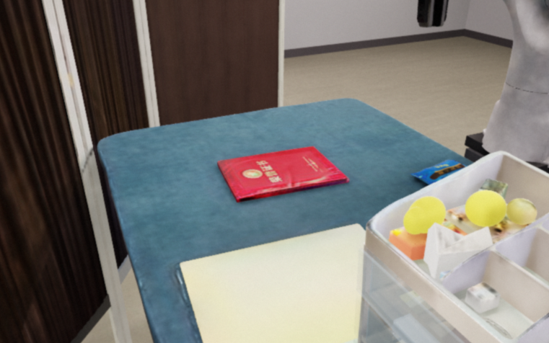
1. Estimate the distance between the camera and the small white block at 475,298.
1) 0.334 m
2) 0.208 m
1
2. Which has more distance from the camera: the red certificate folder at 276,166 or the spot at pixel 497,195?
1) the spot at pixel 497,195
2) the red certificate folder at 276,166
2
3. please estimate depth for the spot at pixel 117,154
1) 0.975 m
2) 1.703 m
3) 0.558 m
1
4. Which one's nearer, the yellow toy at 419,222 or the spot at pixel 201,126?
1) the yellow toy at 419,222
2) the spot at pixel 201,126
1
